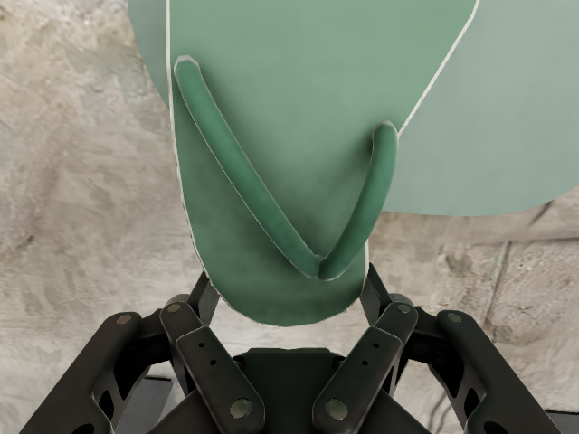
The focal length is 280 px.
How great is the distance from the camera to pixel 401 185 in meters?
0.237

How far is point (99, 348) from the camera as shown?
0.320ft

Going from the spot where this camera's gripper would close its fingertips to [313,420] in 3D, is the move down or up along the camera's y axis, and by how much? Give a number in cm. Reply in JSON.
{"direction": "down", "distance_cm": 2.3}

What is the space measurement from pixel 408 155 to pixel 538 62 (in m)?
0.108

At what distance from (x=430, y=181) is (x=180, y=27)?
0.694ft

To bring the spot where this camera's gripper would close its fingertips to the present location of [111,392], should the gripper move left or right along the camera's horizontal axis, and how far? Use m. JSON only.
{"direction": "left", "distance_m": 0.061}

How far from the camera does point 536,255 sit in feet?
1.033

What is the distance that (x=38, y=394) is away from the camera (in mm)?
391

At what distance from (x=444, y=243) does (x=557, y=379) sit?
0.955ft

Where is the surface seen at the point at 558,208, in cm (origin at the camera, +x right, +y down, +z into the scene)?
(28.6, -0.9, 29.4)

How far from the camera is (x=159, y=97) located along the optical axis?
0.253 meters

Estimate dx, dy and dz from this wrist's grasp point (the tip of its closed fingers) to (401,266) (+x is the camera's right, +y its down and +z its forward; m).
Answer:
(0.129, 0.025, 0.144)

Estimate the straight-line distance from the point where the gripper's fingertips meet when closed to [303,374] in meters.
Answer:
0.086

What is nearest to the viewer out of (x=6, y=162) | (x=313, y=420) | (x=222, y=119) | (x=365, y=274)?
(x=313, y=420)

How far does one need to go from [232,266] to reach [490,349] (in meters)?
0.110

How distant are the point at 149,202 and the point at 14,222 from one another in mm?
149

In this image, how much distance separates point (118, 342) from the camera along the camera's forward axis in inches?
3.99

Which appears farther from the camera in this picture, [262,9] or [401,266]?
[401,266]

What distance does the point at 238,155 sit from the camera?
9.4cm

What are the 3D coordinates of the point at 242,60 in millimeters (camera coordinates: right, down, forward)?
(-18, -61, 108)

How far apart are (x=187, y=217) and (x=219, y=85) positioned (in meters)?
0.060

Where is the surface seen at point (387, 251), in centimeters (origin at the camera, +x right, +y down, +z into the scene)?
(11.0, 3.9, 31.2)

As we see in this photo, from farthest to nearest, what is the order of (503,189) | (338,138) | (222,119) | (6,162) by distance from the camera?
(6,162), (503,189), (338,138), (222,119)

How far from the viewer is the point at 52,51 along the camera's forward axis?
239 millimetres

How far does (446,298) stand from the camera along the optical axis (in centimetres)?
33.6

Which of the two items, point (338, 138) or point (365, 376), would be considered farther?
point (338, 138)

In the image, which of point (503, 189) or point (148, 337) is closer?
point (148, 337)
